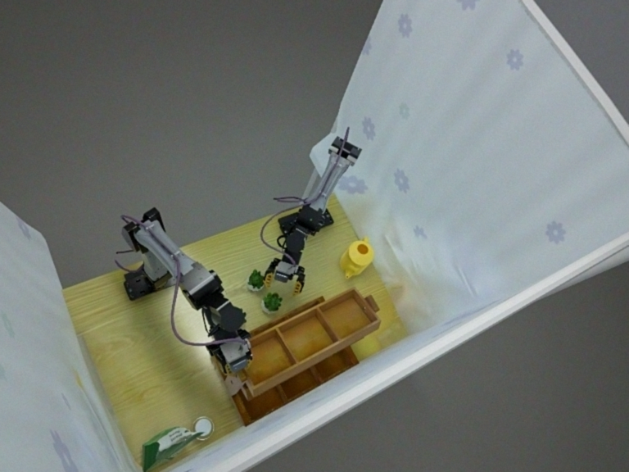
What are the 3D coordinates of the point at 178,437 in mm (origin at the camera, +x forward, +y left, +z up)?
(1333, 366, -541)

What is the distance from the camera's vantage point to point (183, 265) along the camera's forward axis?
3.818 ft

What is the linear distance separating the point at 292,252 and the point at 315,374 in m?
0.411

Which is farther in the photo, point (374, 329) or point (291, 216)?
point (291, 216)

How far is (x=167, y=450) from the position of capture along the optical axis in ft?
4.331

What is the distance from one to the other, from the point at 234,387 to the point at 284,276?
337 millimetres

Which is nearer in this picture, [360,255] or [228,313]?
[228,313]

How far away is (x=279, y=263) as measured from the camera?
4.896 feet

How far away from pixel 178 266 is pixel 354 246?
0.733m

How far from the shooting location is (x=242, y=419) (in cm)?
150.8

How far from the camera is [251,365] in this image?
1.279m

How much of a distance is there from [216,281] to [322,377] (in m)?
0.639

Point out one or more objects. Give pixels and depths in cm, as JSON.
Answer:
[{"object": "yellow watering can", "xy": [350, 259], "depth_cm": 171.1}]

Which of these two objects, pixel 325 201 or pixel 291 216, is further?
pixel 291 216

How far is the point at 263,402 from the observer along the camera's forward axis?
5.132 feet

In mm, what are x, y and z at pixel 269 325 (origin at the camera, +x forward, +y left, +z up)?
(1656, 151, -299)

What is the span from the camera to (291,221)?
1.812 meters

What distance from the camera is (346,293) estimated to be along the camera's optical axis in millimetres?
1389
